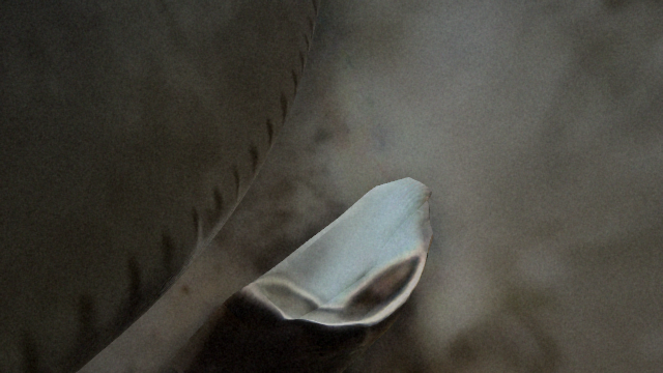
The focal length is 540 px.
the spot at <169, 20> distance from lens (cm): 11.7
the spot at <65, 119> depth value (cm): 8.6
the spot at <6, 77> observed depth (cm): 7.9
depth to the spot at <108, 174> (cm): 9.5
